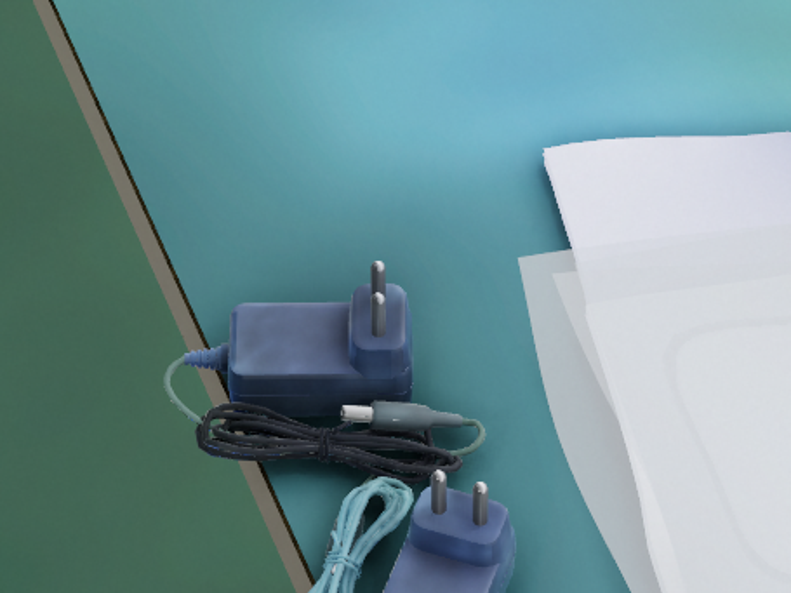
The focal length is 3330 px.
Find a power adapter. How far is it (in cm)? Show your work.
Location: (352, 383)
Endpoints: (224, 459), (413, 349)
Size in pixels = sqrt((413 - 224)**2 + (459 - 349)**2) = 219 px
Real size ~ 7.3 cm
Depth = focal length * real size / size in pixels = 3330 * 7.3 / 219 = 111.0 cm
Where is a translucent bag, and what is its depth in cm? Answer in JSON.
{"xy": [581, 374], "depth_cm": 112.8}
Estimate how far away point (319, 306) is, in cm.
114.0
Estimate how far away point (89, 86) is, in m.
1.24
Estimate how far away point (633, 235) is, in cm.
117.9
